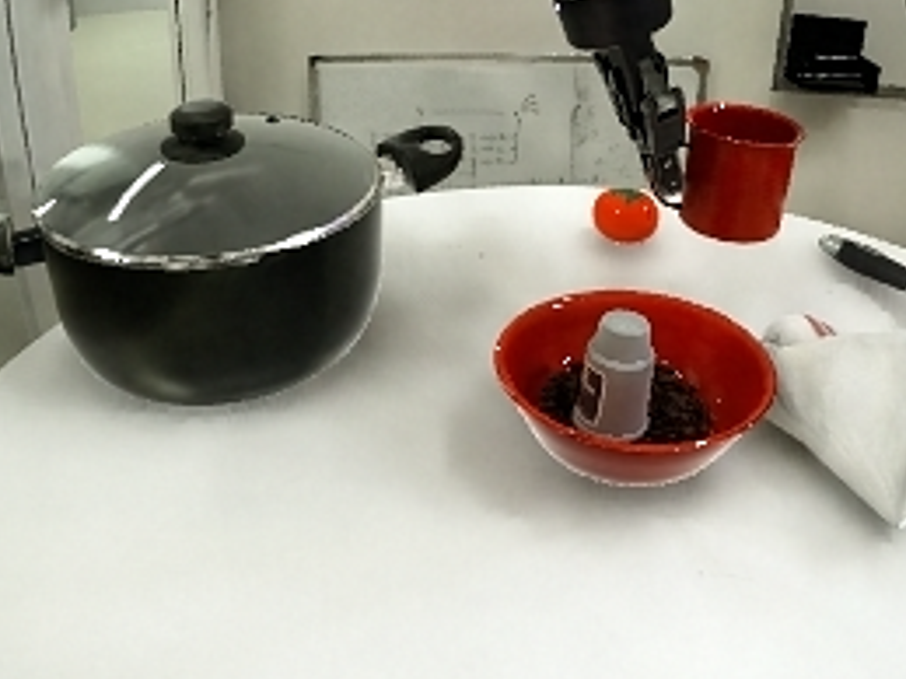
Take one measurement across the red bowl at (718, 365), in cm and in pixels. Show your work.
Physical size ≈ 15.3 cm
Edge pixels: (503, 388), (775, 388)
Size in pixels = 775 - 503 = 272 px
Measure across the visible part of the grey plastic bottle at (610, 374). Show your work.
Physical size ≈ 3.8 cm
Edge pixels: (584, 371), (650, 379)
Size in pixels = sqrt((650 - 584)^2 + (379 - 371)^2) = 66 px
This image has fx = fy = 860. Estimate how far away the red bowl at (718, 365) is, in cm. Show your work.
Distance = focal length * physical size / size in pixels = 860 * 15.3 / 272 = 48.4 cm
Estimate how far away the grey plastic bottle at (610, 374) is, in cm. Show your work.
Distance = focal length * physical size / size in pixels = 860 * 3.8 / 66 = 49.5 cm
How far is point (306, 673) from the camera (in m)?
0.351
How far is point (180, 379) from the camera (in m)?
0.489
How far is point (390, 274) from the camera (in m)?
0.683
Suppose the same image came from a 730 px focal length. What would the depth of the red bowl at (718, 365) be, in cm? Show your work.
Distance = focal length * physical size / size in pixels = 730 * 15.3 / 272 = 41.1 cm
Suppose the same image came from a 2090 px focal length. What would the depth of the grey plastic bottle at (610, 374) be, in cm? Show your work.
Distance = focal length * physical size / size in pixels = 2090 * 3.8 / 66 = 120.3 cm
